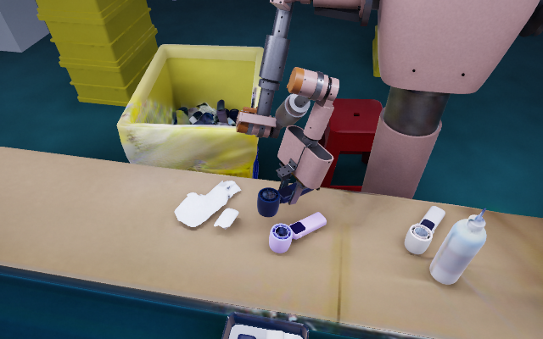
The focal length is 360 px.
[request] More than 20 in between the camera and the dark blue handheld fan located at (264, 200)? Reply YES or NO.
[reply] YES.
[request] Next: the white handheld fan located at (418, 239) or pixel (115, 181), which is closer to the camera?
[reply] The white handheld fan located at (418, 239).
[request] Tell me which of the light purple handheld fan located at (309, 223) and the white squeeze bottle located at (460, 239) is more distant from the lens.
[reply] The light purple handheld fan.
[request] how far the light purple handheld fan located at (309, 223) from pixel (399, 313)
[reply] About 11.3 in.
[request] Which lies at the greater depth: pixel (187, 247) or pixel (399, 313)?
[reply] Pixel (187, 247).
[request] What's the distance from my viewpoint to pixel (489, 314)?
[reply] About 30.7 in.
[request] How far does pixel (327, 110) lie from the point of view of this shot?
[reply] About 30.0 in.
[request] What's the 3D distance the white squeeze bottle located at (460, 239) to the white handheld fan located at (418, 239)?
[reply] About 5.2 in.
